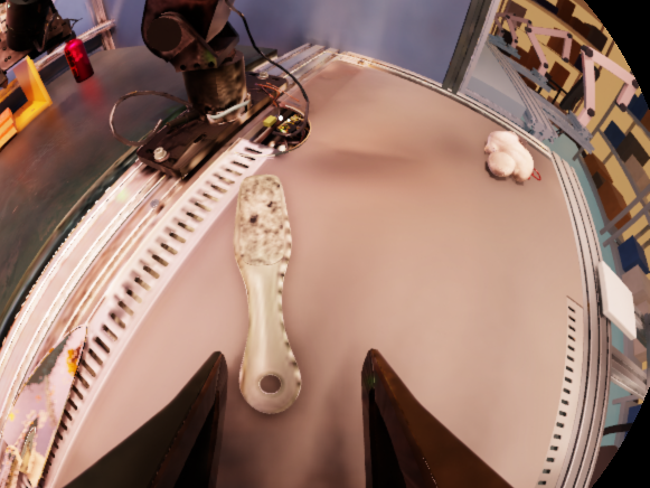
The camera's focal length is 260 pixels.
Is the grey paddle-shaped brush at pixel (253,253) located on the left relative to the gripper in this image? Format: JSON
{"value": true}
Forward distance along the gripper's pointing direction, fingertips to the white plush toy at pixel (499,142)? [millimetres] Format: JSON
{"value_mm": 213}
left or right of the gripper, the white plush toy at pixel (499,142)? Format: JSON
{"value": "right"}
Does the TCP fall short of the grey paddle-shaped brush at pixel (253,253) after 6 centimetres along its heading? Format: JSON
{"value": true}
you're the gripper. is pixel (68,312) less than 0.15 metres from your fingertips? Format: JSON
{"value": false}
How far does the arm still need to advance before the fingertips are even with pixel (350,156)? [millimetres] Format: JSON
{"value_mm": 188}
